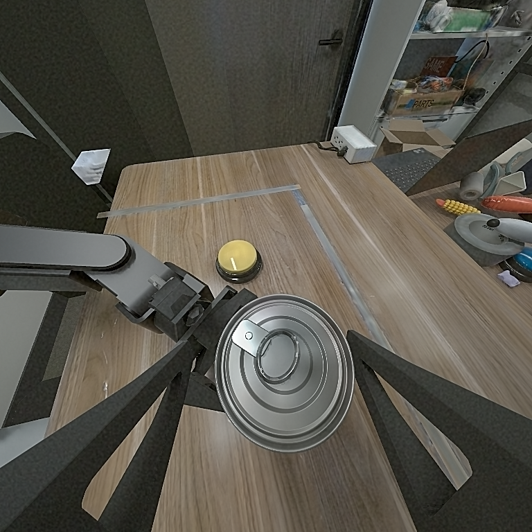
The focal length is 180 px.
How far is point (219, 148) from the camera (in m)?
1.557
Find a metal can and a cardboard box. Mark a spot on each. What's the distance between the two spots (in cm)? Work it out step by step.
Metal can: at (268, 401), depth ≈ 8.1 cm
Cardboard box: at (415, 100), depth ≈ 122.0 cm
Gap in the image plane ≈ 154.2 cm
Depth gap = 122.0 - 8.1 = 113.9 cm
Total distance = sqrt(gap in the image plane^2 + depth gap^2) = sqrt(154.2^2 + 113.9^2) = 191.7 cm
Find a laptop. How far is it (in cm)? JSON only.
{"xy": [464, 161], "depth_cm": 48.0}
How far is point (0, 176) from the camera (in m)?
0.870
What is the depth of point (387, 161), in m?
0.678
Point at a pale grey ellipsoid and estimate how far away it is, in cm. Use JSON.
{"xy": [506, 225], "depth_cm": 41.1}
